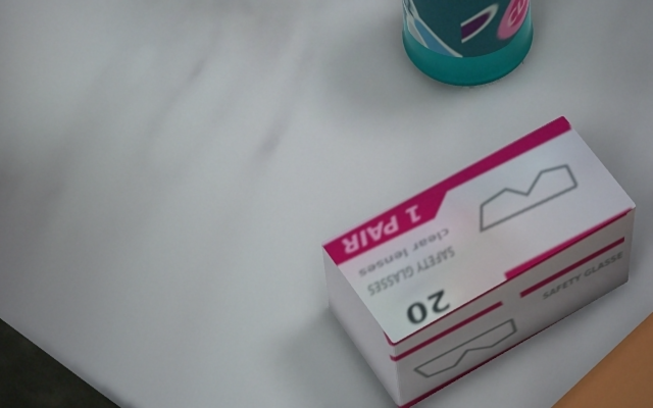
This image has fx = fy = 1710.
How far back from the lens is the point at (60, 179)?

83.4 centimetres

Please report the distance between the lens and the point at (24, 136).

85.1 centimetres

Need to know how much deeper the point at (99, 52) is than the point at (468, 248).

15.8 centimetres

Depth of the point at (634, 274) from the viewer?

77.4 centimetres

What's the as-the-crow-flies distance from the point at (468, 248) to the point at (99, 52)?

25.5 centimetres

